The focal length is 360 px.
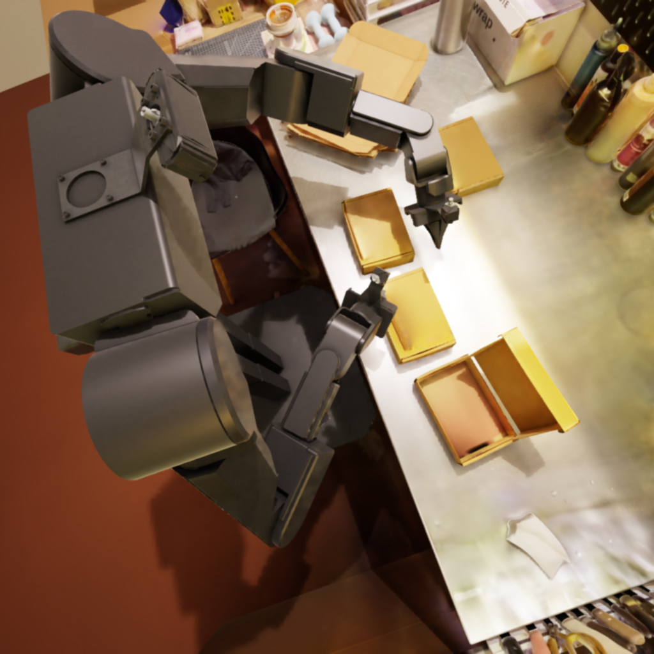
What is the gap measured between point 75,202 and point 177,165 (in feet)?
0.412

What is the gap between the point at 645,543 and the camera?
2.129 feet

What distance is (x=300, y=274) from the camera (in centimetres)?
169.7

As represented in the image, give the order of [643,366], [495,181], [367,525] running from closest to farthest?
[643,366], [495,181], [367,525]

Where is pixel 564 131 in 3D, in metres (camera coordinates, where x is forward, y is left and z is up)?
(0.898, -0.597, 0.491)

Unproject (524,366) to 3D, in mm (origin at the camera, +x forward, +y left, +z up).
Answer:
(600, -332, -66)

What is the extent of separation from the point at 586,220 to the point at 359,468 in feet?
3.668

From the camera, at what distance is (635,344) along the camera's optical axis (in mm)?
742

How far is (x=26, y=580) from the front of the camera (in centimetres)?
147.4

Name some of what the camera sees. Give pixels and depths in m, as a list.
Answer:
- closed cardboard box (381,219): 0.847 m
- cream-yellow bottle (636,105): 0.711 m
- steel tumbler (445,38): 0.971 m

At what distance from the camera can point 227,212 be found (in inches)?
49.60

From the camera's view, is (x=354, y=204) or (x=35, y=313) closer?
(x=354, y=204)

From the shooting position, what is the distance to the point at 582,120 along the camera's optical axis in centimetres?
82.9

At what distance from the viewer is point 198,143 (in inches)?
11.29

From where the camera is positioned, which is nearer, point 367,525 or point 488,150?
point 488,150

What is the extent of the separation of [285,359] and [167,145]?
42.91 inches

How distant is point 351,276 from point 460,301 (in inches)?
10.15

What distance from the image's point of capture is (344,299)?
69.5cm
